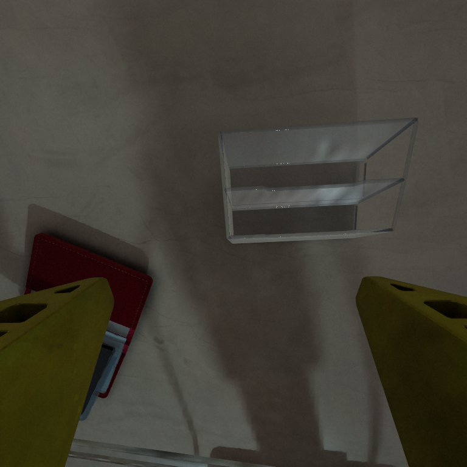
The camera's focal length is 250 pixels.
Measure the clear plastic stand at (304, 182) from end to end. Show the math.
Physical span ≈ 10.3 cm
Edge pixels: (222, 188), (407, 176)
Span in pixels = √((407 - 222)² + (188 - 176)²) = 185 px
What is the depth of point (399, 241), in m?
0.210
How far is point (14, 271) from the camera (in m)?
0.229
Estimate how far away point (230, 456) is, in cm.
27.5
